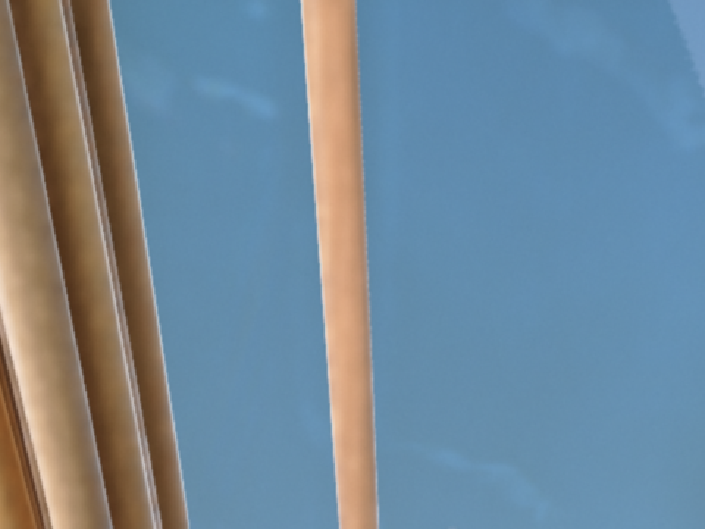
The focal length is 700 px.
Is the distance from the camera to the point at (370,448) greater than the distance to the chopstick at (322,50)?
yes

Is the distance from the camera to the point at (6,47) greater than the distance to the point at (137,218)?
no

Is the distance from the camera to the point at (62,360) greater than the distance to the point at (369,354)?
no

